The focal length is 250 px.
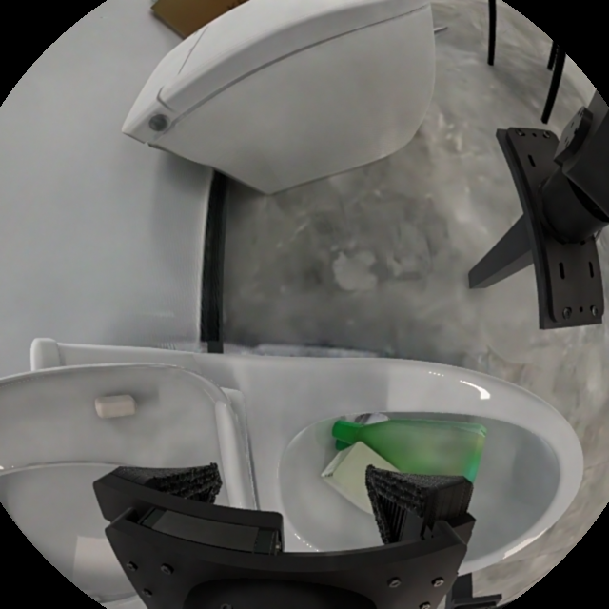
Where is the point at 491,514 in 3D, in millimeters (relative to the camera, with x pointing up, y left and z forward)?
(-308, -275, 198)

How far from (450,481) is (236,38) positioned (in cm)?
53.7

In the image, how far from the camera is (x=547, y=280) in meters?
0.143

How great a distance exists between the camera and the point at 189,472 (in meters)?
0.092

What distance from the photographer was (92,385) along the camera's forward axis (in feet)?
0.518

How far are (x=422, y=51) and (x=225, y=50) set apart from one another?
35.2 cm

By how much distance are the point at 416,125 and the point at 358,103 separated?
208 millimetres

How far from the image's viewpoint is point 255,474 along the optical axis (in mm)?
278

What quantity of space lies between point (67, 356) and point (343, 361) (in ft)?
1.030

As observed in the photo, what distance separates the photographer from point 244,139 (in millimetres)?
465

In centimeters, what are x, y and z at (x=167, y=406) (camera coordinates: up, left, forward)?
(-10.4, 13.9, 21.4)

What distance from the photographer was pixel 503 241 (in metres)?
0.265

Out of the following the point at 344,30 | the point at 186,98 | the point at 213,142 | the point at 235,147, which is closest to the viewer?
the point at 344,30

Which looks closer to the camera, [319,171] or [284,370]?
[284,370]

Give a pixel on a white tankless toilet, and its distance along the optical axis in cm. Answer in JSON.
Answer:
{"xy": [364, 68], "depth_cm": 28.9}

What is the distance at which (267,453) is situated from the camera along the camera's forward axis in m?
0.272

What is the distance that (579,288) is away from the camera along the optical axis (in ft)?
0.400

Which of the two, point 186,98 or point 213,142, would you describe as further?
point 213,142
